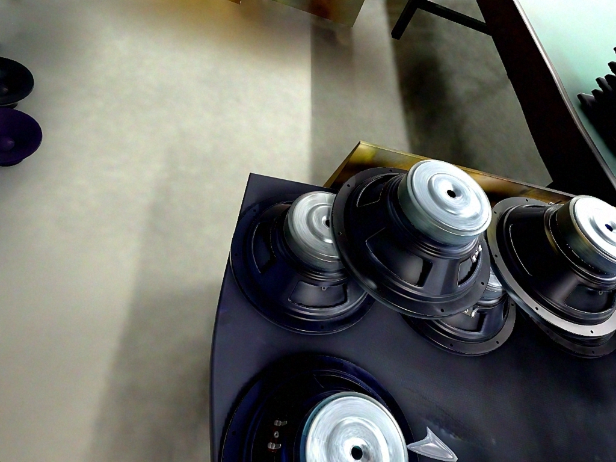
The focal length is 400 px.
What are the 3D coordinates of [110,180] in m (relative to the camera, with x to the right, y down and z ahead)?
(-0.629, -0.162, 1.261)

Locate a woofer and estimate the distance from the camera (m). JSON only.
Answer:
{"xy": [389, 211], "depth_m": 0.419}

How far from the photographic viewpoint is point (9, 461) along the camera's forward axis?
33.08 inches

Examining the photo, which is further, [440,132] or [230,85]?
[440,132]

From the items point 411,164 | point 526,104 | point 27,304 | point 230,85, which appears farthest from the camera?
point 230,85

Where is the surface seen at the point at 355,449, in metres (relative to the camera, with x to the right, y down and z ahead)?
(0.042, 0.193, 0.348)

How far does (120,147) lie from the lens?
1.336 metres

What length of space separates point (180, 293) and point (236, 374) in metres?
0.776

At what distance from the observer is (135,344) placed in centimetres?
103.7

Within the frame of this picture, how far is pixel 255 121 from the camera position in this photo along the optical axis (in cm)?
161.2

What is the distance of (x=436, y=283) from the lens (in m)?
0.417

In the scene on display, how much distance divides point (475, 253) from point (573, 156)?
732 mm

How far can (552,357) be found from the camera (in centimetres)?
56.2

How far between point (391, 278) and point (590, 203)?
0.892ft

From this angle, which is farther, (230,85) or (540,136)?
(230,85)

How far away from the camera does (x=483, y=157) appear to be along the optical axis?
2020 millimetres

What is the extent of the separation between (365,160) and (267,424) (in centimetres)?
35.6

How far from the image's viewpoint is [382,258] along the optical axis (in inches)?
16.77
